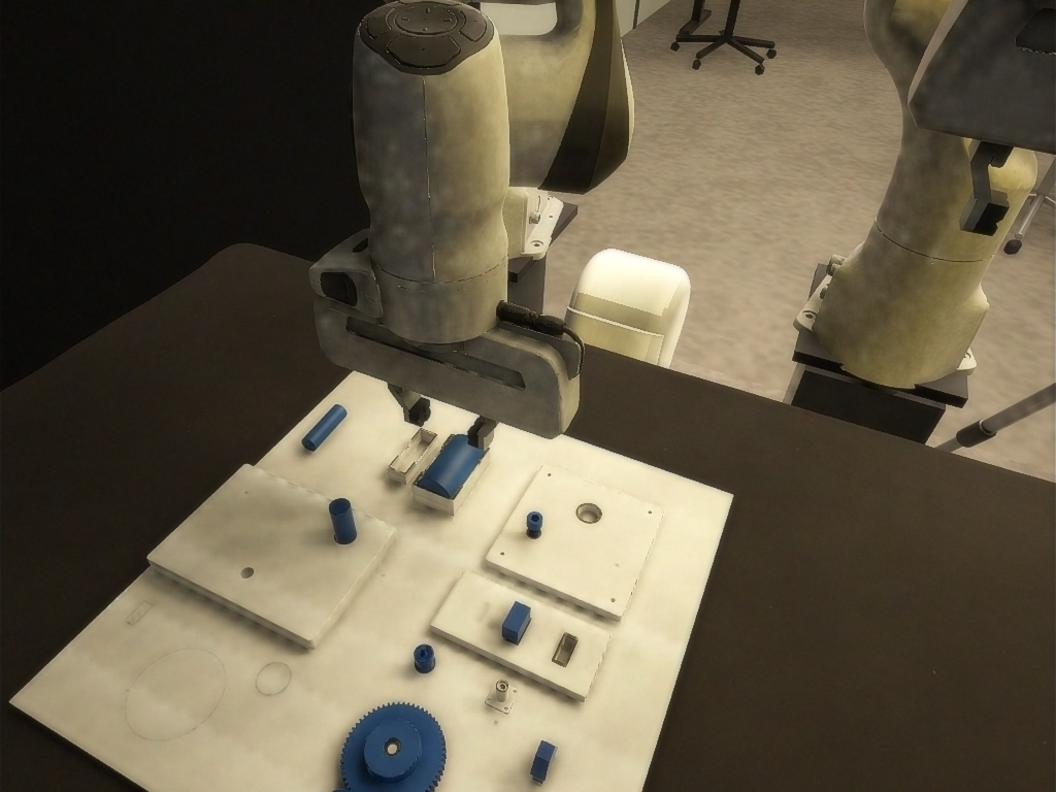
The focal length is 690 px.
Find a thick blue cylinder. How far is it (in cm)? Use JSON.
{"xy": [463, 456], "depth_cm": 57.0}
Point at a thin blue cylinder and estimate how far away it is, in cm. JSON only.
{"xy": [332, 420], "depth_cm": 62.1}
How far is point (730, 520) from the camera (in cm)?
57.8
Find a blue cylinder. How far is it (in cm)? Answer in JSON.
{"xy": [340, 508], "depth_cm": 50.2}
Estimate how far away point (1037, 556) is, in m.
0.562
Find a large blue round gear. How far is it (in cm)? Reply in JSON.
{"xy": [364, 776], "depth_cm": 40.6}
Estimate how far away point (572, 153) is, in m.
0.438
